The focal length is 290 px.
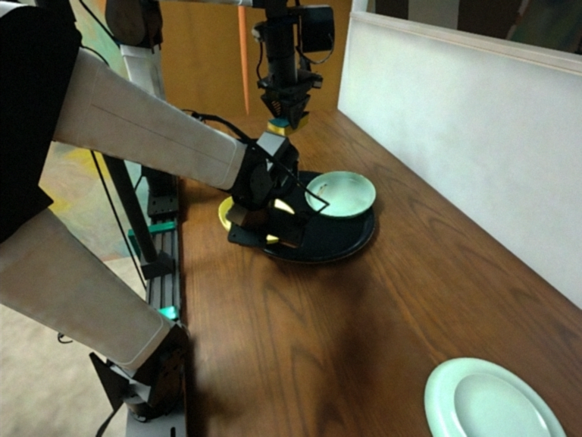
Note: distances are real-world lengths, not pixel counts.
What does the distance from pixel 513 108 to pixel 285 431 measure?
0.758 meters

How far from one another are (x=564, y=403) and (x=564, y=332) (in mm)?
145

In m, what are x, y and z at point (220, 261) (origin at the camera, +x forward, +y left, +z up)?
(0.621, 0.152, -0.093)

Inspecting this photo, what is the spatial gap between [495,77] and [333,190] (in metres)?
0.449

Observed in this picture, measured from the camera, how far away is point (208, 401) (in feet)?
1.371

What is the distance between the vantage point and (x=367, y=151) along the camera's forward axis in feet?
3.436

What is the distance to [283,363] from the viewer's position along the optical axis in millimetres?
463

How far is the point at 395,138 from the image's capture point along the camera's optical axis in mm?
1012

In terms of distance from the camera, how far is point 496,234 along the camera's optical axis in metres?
0.709

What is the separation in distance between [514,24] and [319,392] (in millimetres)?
837

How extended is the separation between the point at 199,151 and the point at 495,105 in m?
0.709

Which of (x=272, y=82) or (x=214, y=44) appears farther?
(x=214, y=44)

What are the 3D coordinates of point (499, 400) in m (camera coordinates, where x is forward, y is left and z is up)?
(0.415, -0.302, -0.263)

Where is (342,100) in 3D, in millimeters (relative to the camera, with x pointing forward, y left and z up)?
(1325, -236, 544)

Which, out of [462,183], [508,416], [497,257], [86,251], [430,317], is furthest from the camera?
[462,183]

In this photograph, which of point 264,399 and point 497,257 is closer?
point 264,399

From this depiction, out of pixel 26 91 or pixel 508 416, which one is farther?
pixel 508 416

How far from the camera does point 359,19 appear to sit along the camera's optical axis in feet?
3.573

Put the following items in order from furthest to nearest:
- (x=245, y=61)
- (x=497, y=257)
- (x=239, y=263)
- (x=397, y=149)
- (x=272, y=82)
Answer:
(x=245, y=61), (x=397, y=149), (x=497, y=257), (x=239, y=263), (x=272, y=82)

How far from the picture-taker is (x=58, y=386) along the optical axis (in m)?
1.082

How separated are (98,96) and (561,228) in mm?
777

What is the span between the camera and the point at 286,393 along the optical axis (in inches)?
16.95

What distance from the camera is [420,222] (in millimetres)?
750
